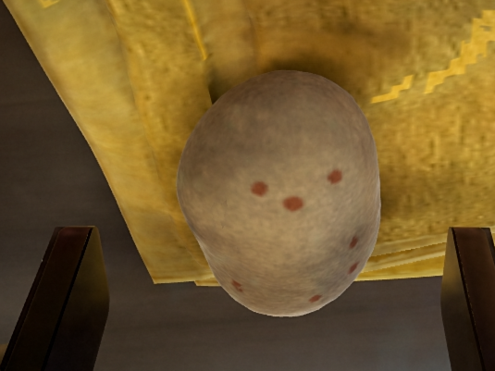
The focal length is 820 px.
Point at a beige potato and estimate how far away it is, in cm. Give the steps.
Pixel: (251, 189)
Endpoints: (196, 238), (375, 147)
Apparent size = sqrt((375 - 196)**2 + (238 - 147)**2) = 201 px
True size ~ 4.0 cm
Distance from the camera = focal length * true size / apparent size = 820 * 4.0 / 201 = 16.3 cm
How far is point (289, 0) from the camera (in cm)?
16.5
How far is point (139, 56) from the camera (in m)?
0.175
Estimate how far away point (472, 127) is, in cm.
19.0
